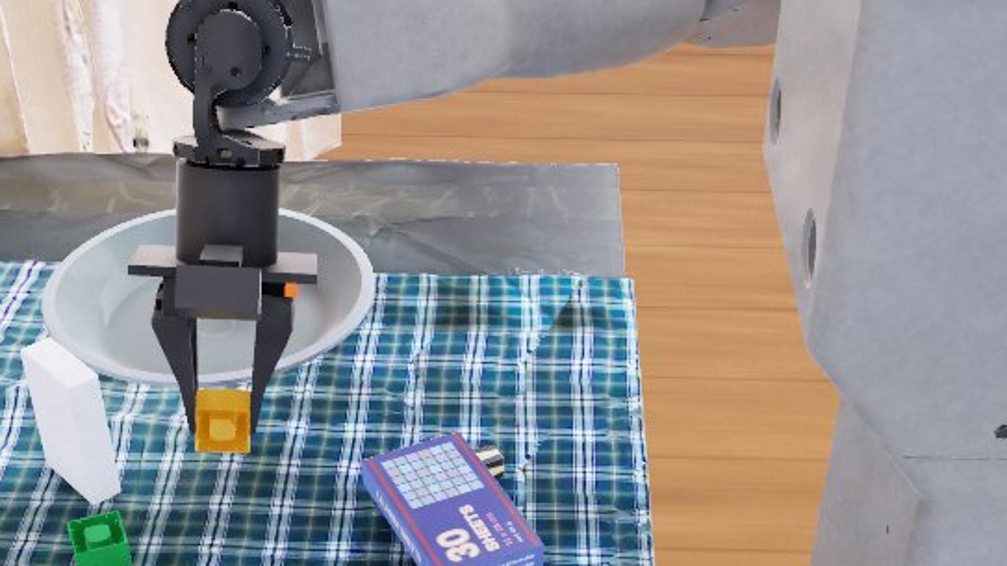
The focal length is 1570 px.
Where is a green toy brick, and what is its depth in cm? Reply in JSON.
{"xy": [93, 542], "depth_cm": 92.8}
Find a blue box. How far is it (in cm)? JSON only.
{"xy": [420, 496], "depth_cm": 93.9}
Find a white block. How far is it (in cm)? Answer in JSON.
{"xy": [84, 437], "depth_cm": 95.9}
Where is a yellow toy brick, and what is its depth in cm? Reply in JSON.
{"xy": [217, 433], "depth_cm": 91.1}
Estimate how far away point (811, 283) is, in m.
0.63
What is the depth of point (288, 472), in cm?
101.9
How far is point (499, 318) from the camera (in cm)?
115.8
